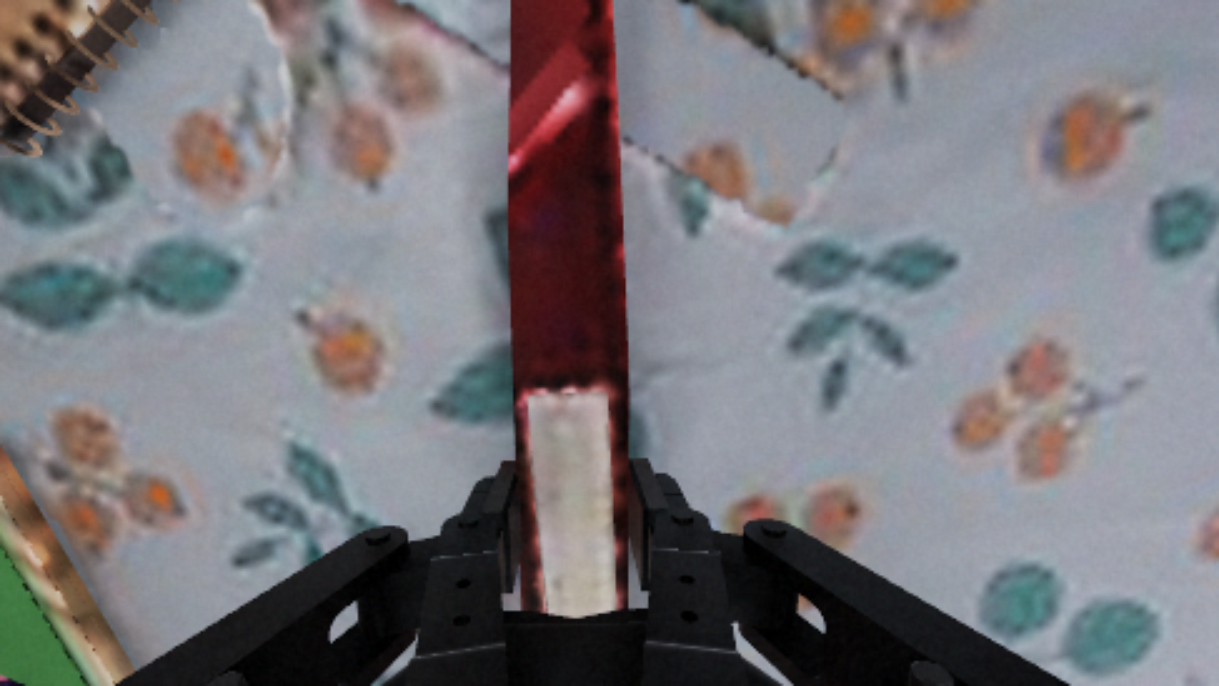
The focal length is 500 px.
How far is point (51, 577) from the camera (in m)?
0.173
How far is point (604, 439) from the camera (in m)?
0.136
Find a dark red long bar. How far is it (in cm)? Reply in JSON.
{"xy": [571, 559], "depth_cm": 14.3}
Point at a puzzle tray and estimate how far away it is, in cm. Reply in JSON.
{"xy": [33, 534], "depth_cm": 17.2}
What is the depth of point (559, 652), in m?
0.074
